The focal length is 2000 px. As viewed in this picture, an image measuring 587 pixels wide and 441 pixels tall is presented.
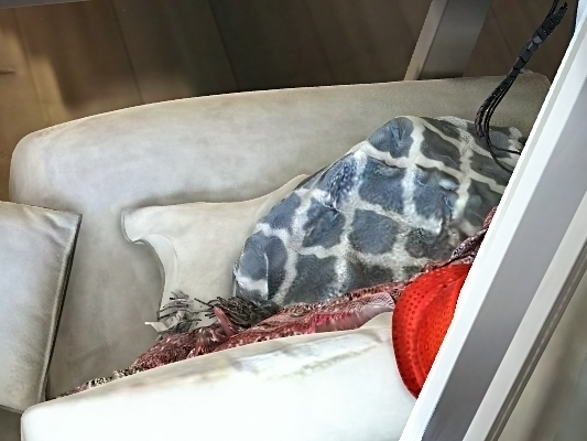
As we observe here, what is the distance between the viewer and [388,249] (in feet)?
9.62

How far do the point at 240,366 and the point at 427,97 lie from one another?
0.89 meters

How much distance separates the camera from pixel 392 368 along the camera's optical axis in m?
2.56

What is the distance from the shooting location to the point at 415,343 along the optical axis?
2.58m

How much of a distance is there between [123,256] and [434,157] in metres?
0.50

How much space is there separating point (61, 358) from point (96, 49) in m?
0.98

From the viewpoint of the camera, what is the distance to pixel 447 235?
9.729 feet

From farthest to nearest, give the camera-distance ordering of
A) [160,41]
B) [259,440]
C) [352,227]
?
[160,41]
[352,227]
[259,440]

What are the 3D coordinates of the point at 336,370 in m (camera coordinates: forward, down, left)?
(2.547, 0.191, -0.055)

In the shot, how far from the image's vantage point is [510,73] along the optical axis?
270.6 centimetres

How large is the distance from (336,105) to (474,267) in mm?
1180

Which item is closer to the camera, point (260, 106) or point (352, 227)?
point (352, 227)

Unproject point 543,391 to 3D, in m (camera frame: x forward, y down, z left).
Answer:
(2.279, 0.195, -0.285)

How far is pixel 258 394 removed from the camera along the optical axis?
2510 millimetres

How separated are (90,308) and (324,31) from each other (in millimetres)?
1102

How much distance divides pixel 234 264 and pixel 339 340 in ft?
1.27

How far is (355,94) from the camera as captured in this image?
3.27m

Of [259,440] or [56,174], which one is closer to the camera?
[259,440]

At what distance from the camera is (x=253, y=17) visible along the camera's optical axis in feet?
12.83

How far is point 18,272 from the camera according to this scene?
2.91m

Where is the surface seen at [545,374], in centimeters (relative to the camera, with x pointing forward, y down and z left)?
(224.6, 17.2, -28.3)

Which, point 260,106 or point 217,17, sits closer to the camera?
point 260,106

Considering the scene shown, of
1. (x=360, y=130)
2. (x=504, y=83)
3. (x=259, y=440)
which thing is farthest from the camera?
(x=360, y=130)
